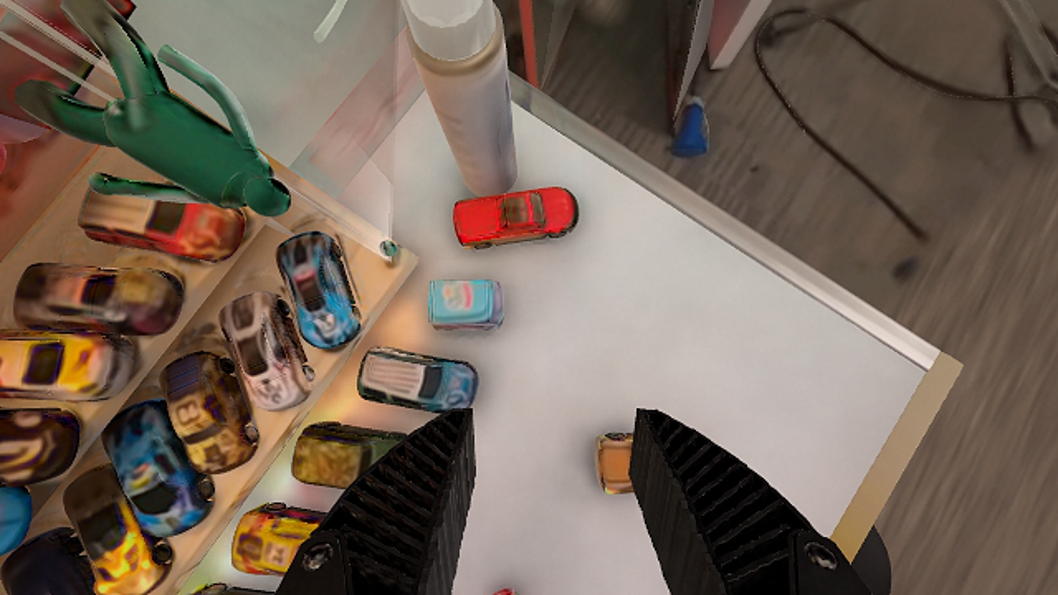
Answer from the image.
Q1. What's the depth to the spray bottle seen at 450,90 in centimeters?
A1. Approx. 14.0cm

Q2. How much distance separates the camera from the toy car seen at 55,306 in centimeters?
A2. Approx. 16.2cm

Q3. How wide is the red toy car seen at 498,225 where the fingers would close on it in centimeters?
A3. Approx. 2.9cm

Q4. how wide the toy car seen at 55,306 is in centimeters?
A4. Approx. 2.9cm

